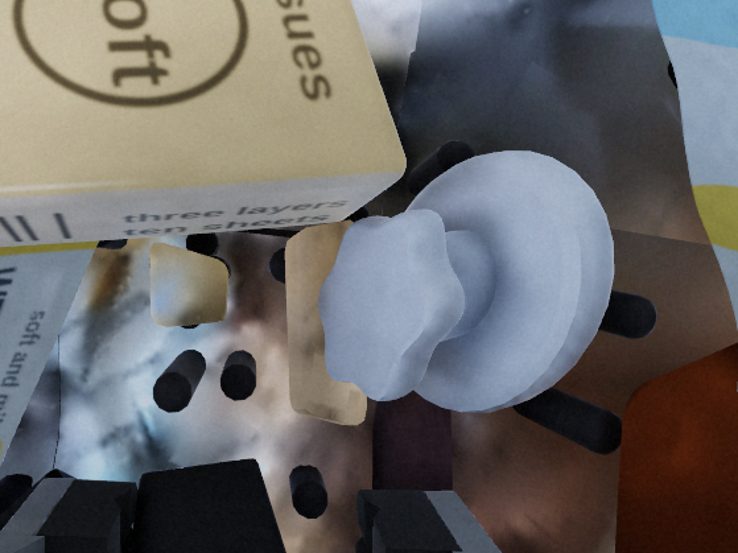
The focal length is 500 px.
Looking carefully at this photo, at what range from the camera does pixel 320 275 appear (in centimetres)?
9.0

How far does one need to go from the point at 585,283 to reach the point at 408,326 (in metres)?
0.021

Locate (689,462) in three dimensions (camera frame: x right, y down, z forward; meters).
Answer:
(0.038, 0.024, 0.084)

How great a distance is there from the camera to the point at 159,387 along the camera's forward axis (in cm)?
8.0

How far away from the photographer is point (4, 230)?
58 mm

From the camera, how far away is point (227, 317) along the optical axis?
0.110 metres

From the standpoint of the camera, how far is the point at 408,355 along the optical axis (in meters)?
0.069

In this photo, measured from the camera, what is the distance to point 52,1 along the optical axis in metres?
0.057

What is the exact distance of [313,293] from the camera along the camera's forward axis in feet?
0.292

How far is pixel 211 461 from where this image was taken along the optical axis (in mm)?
106

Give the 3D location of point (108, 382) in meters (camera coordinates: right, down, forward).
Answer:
(-0.058, 0.023, 0.100)

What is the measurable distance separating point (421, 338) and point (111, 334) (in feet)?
0.226

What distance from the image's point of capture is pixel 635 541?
3.21 inches

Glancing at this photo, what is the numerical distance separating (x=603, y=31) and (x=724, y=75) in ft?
0.124

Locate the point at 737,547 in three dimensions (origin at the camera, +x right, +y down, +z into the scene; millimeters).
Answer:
(42, 33, 82)
